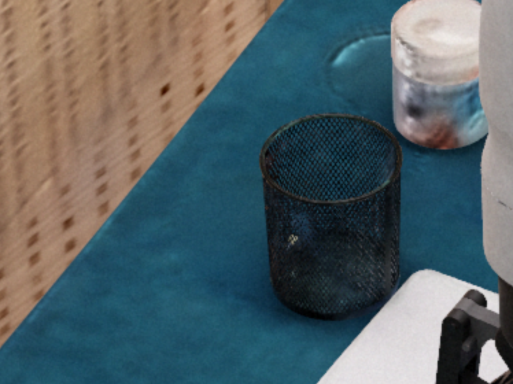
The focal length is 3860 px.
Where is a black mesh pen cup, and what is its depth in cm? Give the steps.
Pixel: (312, 269)
Opposite edges: (266, 216), (400, 216)
Size in the image = 400 - 266 = 134 px
Physical size: about 8.5 cm
Distance = focal length * physical size / size in the image = 3860 * 8.5 / 134 = 244.9 cm
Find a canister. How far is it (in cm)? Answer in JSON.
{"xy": [440, 129], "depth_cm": 257.4}
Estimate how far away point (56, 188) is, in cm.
319.6
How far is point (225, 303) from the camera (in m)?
2.47
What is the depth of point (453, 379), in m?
1.90
